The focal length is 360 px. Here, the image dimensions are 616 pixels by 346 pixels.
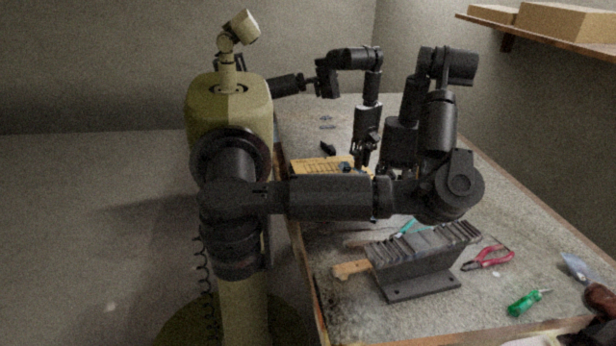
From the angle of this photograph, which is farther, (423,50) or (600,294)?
(600,294)

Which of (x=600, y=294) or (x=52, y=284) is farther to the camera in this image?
(x=52, y=284)

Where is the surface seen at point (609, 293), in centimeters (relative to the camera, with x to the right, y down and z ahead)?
(65.1, 26.1, 77.9)

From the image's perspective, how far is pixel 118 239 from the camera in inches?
91.85

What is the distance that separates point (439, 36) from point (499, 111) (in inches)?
31.95

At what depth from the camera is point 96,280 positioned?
2.043 meters

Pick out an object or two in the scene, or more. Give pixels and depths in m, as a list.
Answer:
- dark grooved metal block (427, 255): 0.745 m
- red handled side cutters (489, 249): 0.898 m
- green screwdriver (524, 304): 0.747 m
- knife (346, 270): 0.819 m

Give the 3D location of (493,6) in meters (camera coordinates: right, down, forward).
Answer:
(0.916, -0.826, 1.785)

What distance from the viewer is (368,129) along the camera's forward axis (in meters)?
1.087

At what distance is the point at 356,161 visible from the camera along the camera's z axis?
1159mm

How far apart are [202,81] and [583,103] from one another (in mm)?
1476

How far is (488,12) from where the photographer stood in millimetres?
1688

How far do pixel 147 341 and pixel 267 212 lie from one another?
62.83 inches

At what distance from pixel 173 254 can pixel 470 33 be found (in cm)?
223.3

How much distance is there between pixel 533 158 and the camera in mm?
1713

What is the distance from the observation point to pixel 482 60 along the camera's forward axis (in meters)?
2.031

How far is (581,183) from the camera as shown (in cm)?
147.5

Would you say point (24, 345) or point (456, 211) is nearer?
point (456, 211)
